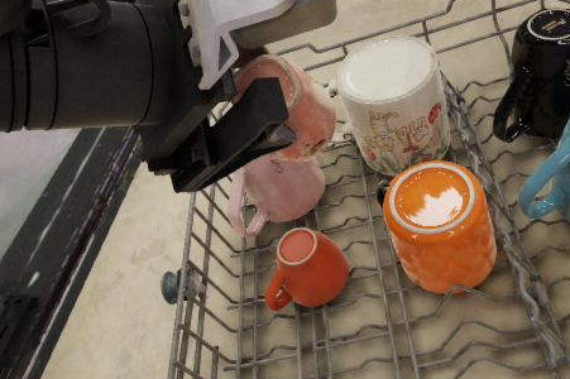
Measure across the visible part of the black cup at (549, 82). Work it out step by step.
Physical size ≈ 12.9 cm
Endpoints: (535, 137), (568, 9)
Size in the image = √((568 - 535)² + (137 - 9)²) = 132 px
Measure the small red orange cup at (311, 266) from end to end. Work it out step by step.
Physical size ≈ 6.9 cm
Endpoints: (302, 304), (320, 232)
Size in the image = √((320 - 302)² + (304 - 232)²) = 74 px
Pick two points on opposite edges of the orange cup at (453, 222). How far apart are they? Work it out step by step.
Physical size ≈ 8.3 cm
Endpoints: (393, 244), (487, 210)
Size in the image = √((487 - 393)² + (244 - 210)²) = 100 px
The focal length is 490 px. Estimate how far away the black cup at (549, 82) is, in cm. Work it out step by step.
Distance = focal length × physical size / size in the image = 490 × 12.9 / 132 = 47.9 cm
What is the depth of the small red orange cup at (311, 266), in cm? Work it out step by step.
Distance = focal length × physical size / size in the image = 490 × 6.9 / 74 = 45.7 cm
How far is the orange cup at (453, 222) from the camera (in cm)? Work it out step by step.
Distance = focal length × physical size / size in the image = 490 × 8.3 / 100 = 40.7 cm
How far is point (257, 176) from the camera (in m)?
0.479
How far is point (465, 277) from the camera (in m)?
0.416
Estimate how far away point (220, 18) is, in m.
0.165
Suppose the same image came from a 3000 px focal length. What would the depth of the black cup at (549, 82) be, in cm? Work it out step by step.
Distance = focal length × physical size / size in the image = 3000 × 12.9 / 132 = 293.2 cm
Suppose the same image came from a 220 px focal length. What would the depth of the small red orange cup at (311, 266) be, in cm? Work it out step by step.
Distance = focal length × physical size / size in the image = 220 × 6.9 / 74 = 20.5 cm
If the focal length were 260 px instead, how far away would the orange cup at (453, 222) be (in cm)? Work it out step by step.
Distance = focal length × physical size / size in the image = 260 × 8.3 / 100 = 21.6 cm
